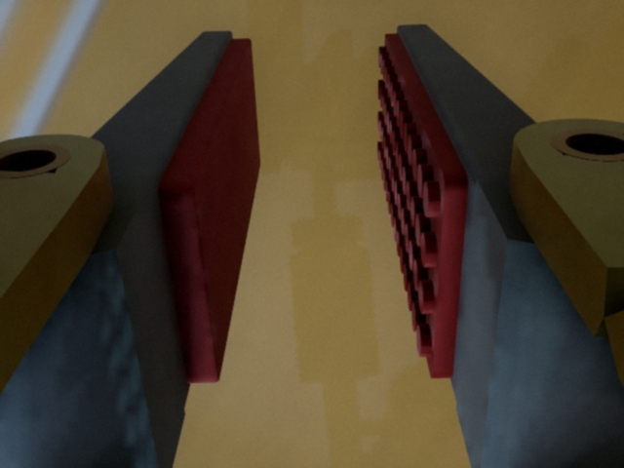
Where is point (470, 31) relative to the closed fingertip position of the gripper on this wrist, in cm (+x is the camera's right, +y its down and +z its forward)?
(3.7, -2.8, 5.5)

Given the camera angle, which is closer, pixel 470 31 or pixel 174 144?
pixel 174 144

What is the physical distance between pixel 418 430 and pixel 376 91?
96 millimetres

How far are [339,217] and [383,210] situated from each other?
11 mm

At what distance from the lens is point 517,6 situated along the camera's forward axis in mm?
161

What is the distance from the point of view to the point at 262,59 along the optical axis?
0.532 ft

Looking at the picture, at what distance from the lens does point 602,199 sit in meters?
0.038

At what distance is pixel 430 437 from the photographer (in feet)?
0.635

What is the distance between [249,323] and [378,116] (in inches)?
3.51

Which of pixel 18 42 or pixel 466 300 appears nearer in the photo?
pixel 466 300

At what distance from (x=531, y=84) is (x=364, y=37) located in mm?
43

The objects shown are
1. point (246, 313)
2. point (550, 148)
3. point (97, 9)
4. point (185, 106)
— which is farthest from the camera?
point (246, 313)

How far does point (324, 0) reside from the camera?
0.159 m

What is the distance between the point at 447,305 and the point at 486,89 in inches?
1.03

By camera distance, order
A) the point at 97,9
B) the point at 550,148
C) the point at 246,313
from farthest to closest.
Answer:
the point at 246,313
the point at 97,9
the point at 550,148

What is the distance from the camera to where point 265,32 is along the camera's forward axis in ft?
0.526

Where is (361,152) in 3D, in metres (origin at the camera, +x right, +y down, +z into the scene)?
(0.012, -0.020, 0.169)

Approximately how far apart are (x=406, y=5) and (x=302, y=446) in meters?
0.121

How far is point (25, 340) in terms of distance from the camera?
34 millimetres

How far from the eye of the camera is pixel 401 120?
76 millimetres

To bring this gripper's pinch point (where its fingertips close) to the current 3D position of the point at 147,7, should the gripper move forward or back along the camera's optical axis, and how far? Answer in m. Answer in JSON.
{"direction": "forward", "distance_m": 0.050}

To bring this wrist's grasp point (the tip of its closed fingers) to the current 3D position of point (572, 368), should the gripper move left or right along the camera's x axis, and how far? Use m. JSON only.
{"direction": "right", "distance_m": 0.018}

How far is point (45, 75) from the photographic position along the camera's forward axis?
0.161 metres

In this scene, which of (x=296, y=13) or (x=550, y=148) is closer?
(x=550, y=148)

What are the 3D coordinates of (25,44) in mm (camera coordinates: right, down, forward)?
(-67, -44, 159)

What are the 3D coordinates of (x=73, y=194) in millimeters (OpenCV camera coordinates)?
(-15, -2, 41)

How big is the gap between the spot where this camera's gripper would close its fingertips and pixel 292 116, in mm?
59
